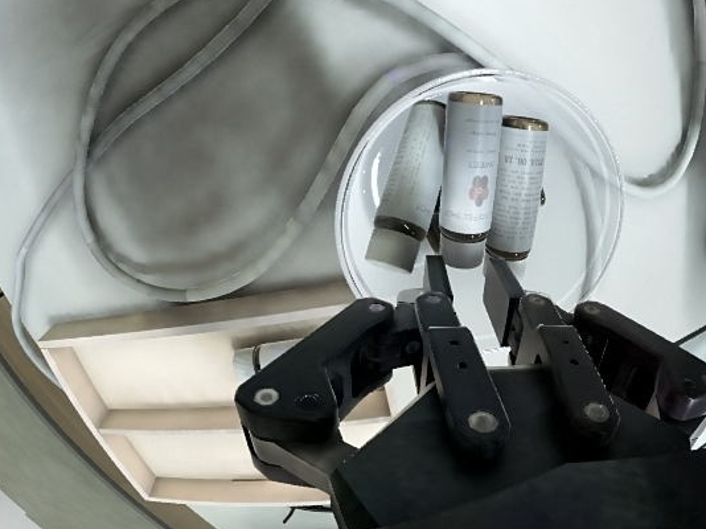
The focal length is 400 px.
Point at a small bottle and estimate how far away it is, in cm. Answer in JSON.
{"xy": [471, 121], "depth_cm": 14.9}
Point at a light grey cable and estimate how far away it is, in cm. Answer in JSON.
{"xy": [201, 62], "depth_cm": 16.6}
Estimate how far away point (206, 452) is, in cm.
27.9
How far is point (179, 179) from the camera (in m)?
0.197
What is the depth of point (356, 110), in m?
0.172
